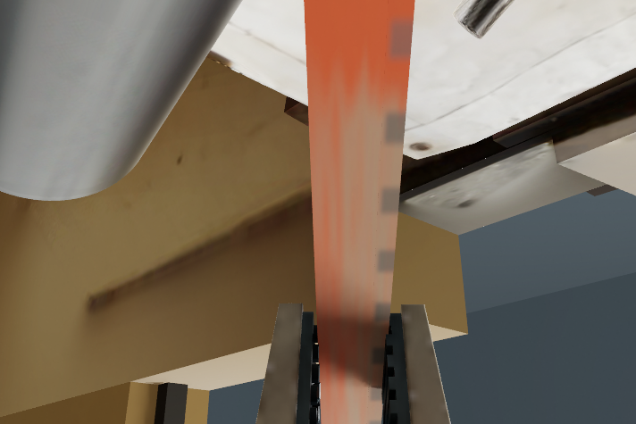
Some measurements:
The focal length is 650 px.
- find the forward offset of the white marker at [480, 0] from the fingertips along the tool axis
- Around 14.3 centimeters.
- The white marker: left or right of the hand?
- Right.
